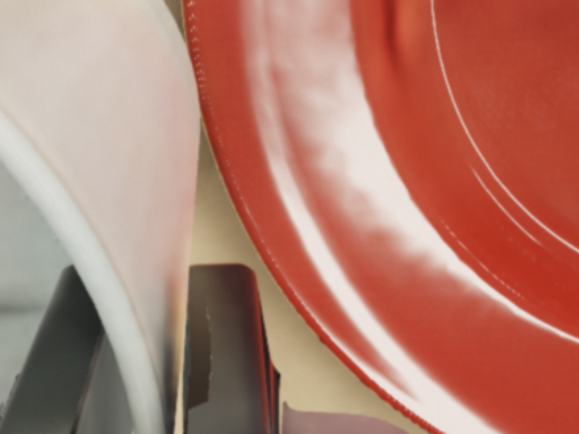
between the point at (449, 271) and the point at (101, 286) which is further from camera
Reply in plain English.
Of the point at (449, 271) and the point at (101, 286), the one sitting further away is the point at (449, 271).

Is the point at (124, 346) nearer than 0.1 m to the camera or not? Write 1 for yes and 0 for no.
1

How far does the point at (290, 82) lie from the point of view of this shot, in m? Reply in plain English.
The picture puts the point at (290, 82) at a depth of 0.227 m.

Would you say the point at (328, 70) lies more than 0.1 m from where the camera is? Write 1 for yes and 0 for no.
1

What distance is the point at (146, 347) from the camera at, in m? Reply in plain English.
As far as I can tell, the point at (146, 347) is 0.088 m from the camera.

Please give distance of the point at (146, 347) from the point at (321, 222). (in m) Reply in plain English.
The distance from the point at (146, 347) to the point at (321, 222) is 0.152 m.

